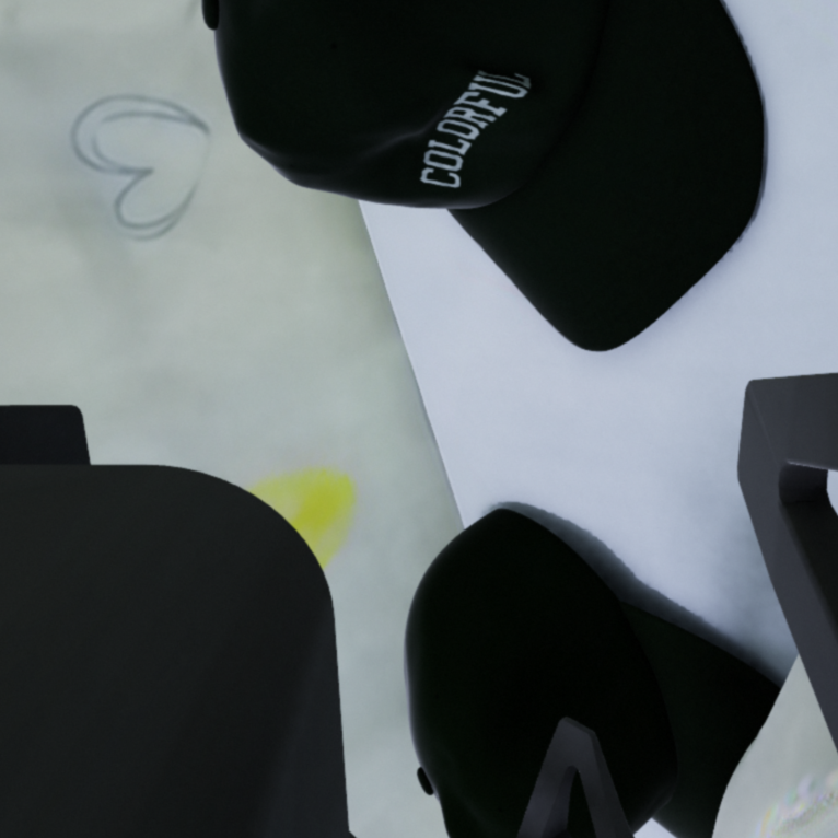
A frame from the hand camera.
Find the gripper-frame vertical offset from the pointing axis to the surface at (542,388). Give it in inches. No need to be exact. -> Down: 4 inches.
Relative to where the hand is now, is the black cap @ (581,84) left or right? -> Right.
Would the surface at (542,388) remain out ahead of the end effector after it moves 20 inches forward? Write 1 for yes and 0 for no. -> 0
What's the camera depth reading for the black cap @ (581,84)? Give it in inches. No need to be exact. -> ~12 inches.
